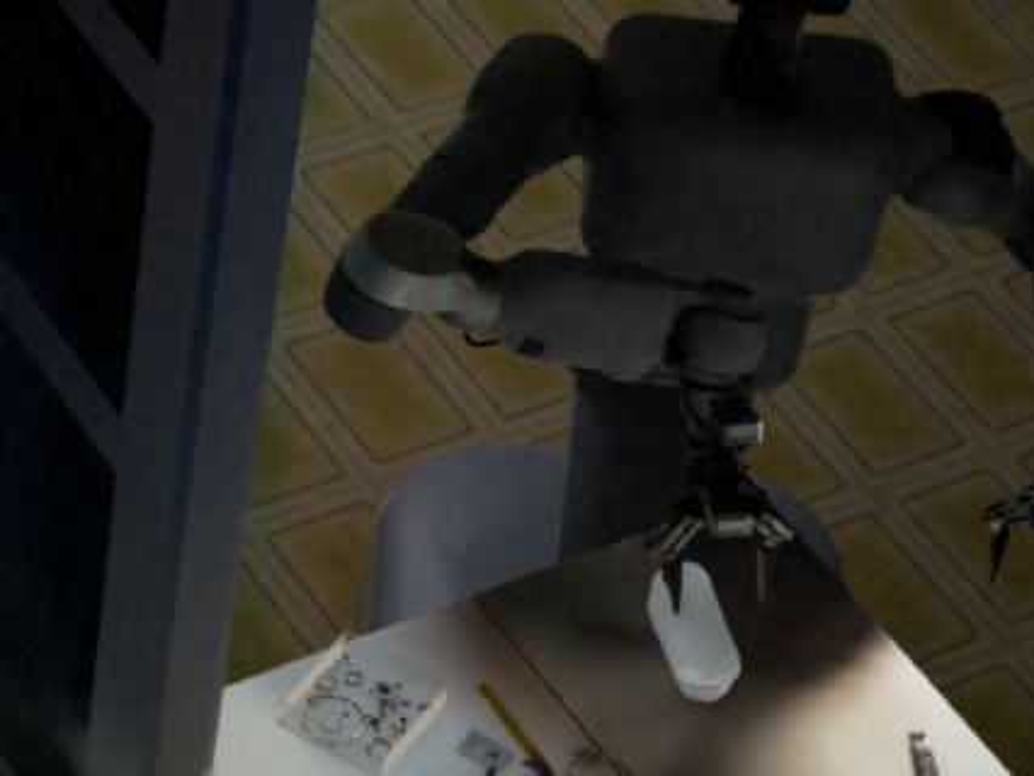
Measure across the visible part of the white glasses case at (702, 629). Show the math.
True span ≈ 6.8 cm
Opposite edges: (662, 644), (725, 621)
Span in the image = √((725 − 662)² + (644 − 621)²) = 67 px
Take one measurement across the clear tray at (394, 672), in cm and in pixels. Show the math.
True span ≈ 12.9 cm
Opposite edges: (305, 673), (419, 735)
Span in the image = √((419 − 305)² + (735 − 673)²) = 130 px
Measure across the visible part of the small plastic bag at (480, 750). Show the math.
True span ≈ 5.0 cm
Opposite edges: (463, 739), (505, 766)
Span in the image = √((505 − 463)² + (766 − 739)²) = 50 px
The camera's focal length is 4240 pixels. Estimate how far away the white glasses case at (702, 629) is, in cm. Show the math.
Distance from the camera = focal length × true span / span in the image = 4240 × 6.8 / 67 = 430.3 cm
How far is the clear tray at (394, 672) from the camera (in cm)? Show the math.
Distance from the camera = focal length × true span / span in the image = 4240 × 12.9 / 130 = 420.7 cm
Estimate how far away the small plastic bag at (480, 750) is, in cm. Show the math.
Distance from the camera = focal length × true span / span in the image = 4240 × 5.0 / 50 = 424.0 cm
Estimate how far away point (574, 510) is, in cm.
491.9
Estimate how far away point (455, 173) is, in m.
4.103
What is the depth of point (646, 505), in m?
4.913
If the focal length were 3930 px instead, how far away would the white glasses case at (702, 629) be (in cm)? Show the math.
Distance from the camera = focal length × true span / span in the image = 3930 × 6.8 / 67 = 398.9 cm
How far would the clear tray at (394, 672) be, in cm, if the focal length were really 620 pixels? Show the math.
Distance from the camera = focal length × true span / span in the image = 620 × 12.9 / 130 = 61.5 cm
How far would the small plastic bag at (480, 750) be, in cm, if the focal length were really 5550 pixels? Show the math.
Distance from the camera = focal length × true span / span in the image = 5550 × 5.0 / 50 = 555.0 cm
